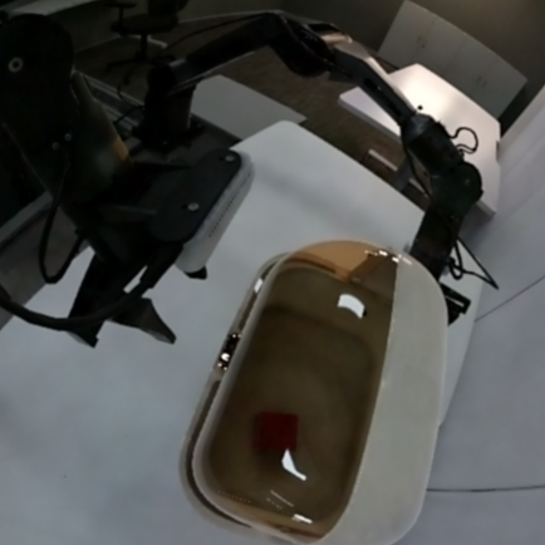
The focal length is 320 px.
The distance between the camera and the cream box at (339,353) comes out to 236 millimetres.
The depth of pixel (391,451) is 192 millimetres.
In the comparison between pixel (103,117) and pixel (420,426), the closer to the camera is pixel (103,117).
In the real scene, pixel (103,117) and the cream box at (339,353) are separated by 229 millimetres, point to point.
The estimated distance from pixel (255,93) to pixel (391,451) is 1623 millimetres.
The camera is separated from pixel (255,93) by 1438 millimetres.
